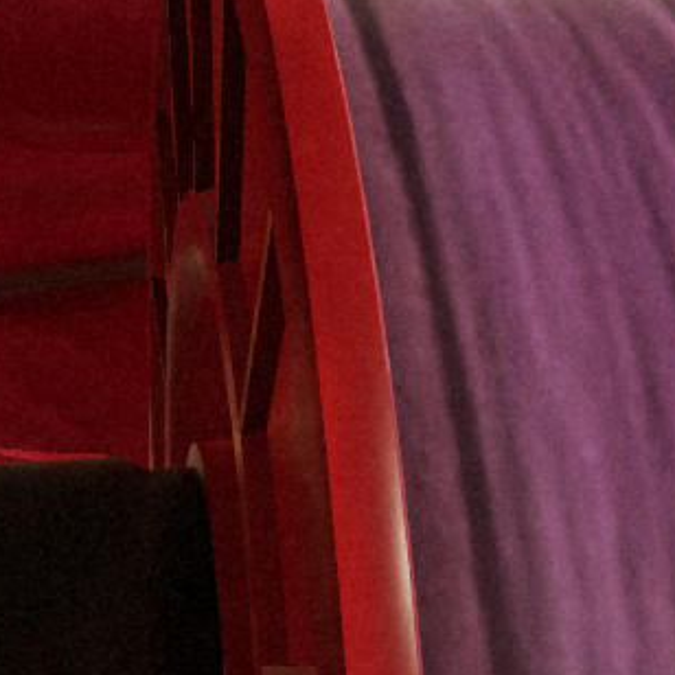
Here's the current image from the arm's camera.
Which has more distance from the camera: point (x=108, y=542) or point (x=351, y=174)? Tell me briefly.
Measured from the camera, the farther of point (x=351, y=174) and point (x=108, y=542) is point (x=108, y=542).
In three-dimensional space, how far apart are point (x=351, y=174) and point (x=47, y=524)? Tell me briefly.
distance from point (x=351, y=174) to point (x=47, y=524) is roughly 3.2 inches
Which is nearer to the camera, would you say: point (x=47, y=524) or point (x=272, y=342)? Tell me briefly.
Looking at point (x=47, y=524) and point (x=272, y=342), the camera sits closer to point (x=272, y=342).
hey which is further back, point (x=226, y=671) or point (x=435, y=97)
Tell me briefly.
From the camera's viewpoint, the farther of point (x=226, y=671) and point (x=435, y=97) is point (x=226, y=671).
what is distance of point (x=603, y=99) to the camera
Tell me briefly.
Along the camera's viewing axis, point (x=603, y=99) is 5.8 inches out.
